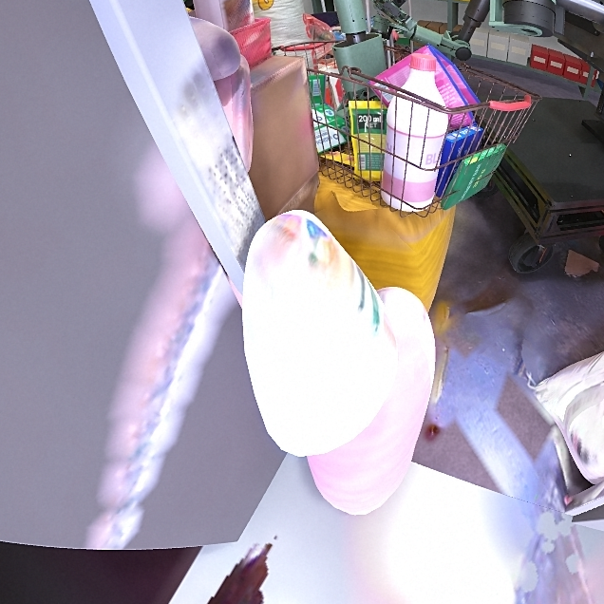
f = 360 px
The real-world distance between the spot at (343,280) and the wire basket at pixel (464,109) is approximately 27 cm.
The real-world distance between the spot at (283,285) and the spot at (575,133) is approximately 107 cm.
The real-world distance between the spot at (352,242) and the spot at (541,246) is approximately 56 cm.
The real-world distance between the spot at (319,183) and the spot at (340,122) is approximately 18 cm.
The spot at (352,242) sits 66 cm from the camera.
